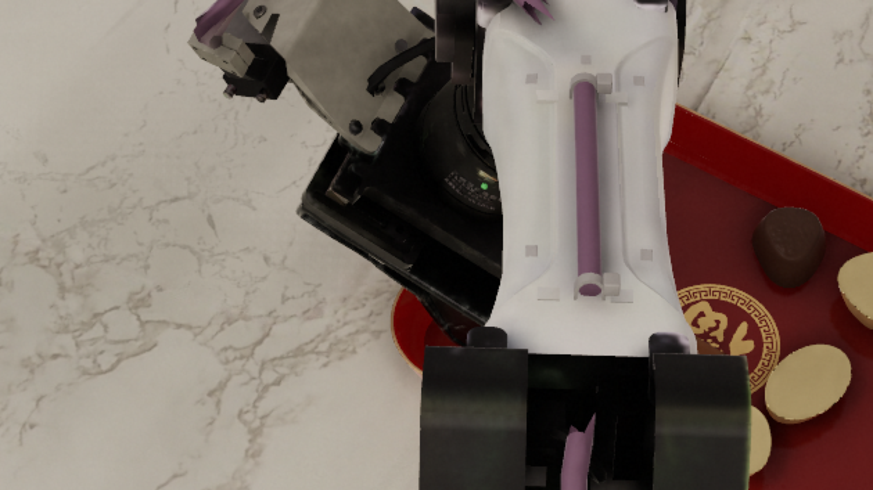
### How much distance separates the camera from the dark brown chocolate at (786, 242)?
4.3 feet.

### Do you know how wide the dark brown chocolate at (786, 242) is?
0.1 feet.

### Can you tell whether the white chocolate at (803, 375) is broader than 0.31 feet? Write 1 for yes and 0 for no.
0

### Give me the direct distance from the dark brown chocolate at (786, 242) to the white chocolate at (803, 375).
0.2 feet.

